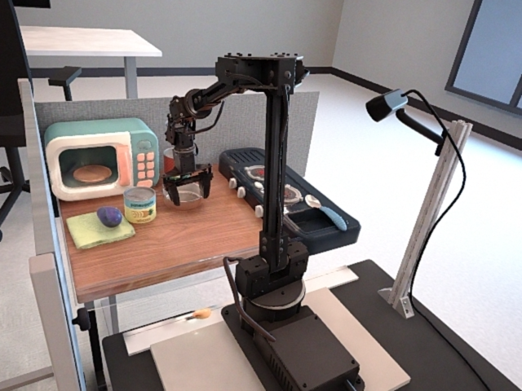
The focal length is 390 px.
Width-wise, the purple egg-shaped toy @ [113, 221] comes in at 48 millimetres.
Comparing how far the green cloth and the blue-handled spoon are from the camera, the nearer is the green cloth.
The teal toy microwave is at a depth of 876 millimetres.
